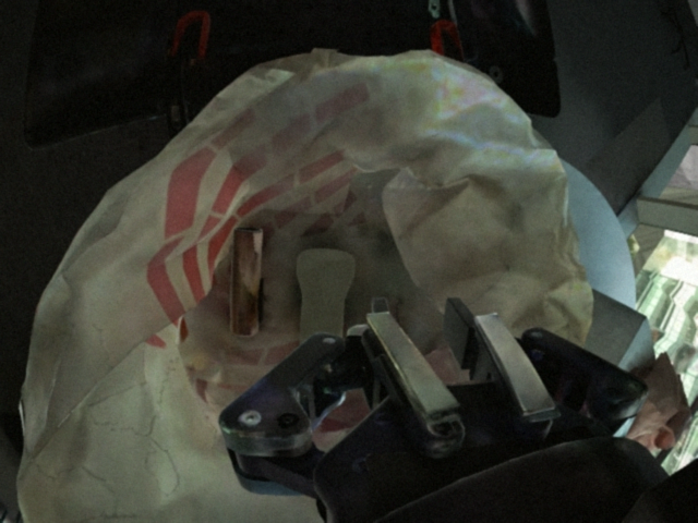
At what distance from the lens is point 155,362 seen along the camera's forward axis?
0.160 meters

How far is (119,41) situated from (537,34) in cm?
45.5

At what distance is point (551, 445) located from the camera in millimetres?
62

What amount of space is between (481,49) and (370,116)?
24.1cm

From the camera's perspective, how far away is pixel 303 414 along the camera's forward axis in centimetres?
7.8

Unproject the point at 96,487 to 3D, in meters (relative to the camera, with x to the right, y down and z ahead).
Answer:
(-0.087, 0.078, 0.070)

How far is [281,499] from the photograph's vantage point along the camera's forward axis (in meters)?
0.112

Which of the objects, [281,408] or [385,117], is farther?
[385,117]

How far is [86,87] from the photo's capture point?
197 millimetres

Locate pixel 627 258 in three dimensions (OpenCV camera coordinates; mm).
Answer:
(504, -5, 442)

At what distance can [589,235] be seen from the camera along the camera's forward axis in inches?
15.45

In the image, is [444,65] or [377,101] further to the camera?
[377,101]

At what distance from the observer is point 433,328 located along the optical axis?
0.344 metres

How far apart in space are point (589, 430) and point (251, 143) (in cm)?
20.2

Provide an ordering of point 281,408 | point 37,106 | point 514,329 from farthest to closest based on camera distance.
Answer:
point 37,106 → point 514,329 → point 281,408

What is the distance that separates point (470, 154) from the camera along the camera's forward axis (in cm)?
15.2

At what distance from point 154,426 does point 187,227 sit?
0.351ft
